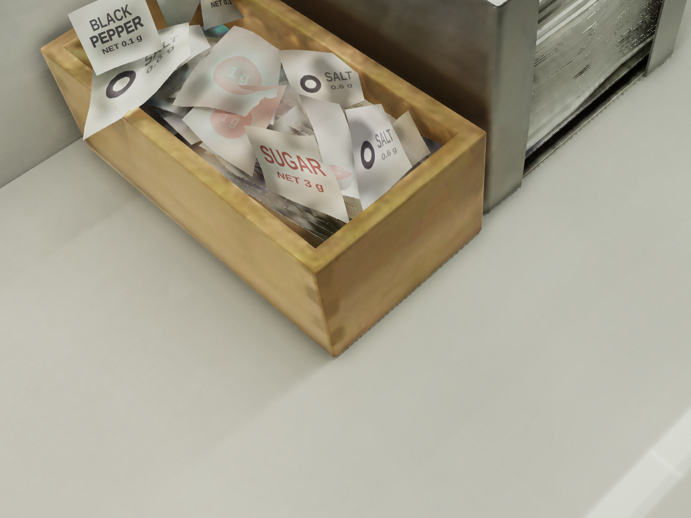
Question: Distance of the salt packet at pixel (372, 167) from camera < 140 mm?
Answer: no

Question: How far from the camera would you say the sugar packet at pixel (280, 157) is in mm? Reply in plain English.
Answer: Maybe 333 mm.

Question: Need depth of the small white packet at pixel (230, 131) from the camera. Measure in mm. Reply in plain English.
Answer: 350 mm or so.

